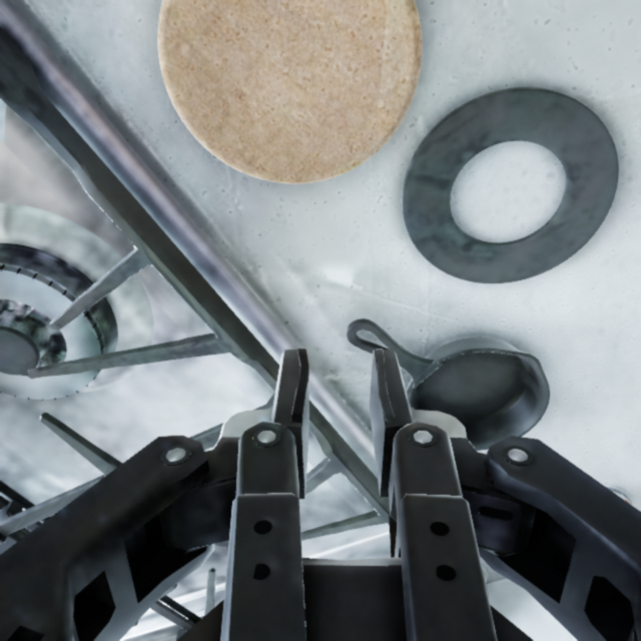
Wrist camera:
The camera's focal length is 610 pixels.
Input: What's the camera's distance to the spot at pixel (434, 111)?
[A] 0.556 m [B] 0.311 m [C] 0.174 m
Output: [B] 0.311 m
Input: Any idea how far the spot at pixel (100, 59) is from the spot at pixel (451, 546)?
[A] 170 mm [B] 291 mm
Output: [B] 291 mm
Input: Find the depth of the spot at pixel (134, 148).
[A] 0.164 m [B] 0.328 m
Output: [B] 0.328 m
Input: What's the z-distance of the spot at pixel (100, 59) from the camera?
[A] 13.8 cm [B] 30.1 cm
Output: [B] 30.1 cm
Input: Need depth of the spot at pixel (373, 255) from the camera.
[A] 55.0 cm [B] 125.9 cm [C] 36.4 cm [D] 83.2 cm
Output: [C] 36.4 cm
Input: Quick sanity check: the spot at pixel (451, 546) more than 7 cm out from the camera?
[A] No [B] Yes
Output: [B] Yes
